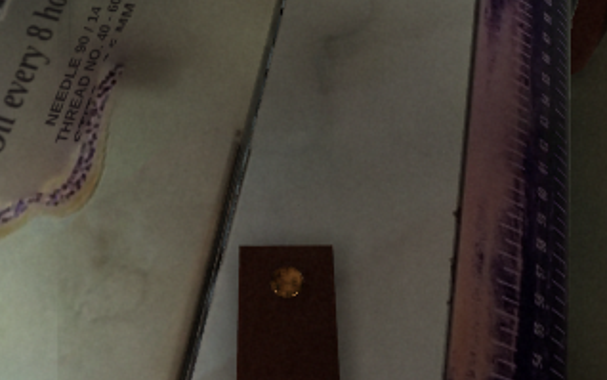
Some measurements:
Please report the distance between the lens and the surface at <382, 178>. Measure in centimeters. approximately 28.4 cm
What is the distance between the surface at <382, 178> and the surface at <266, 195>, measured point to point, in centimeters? approximately 4.0 cm
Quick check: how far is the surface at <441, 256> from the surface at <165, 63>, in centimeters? approximately 12.0 cm
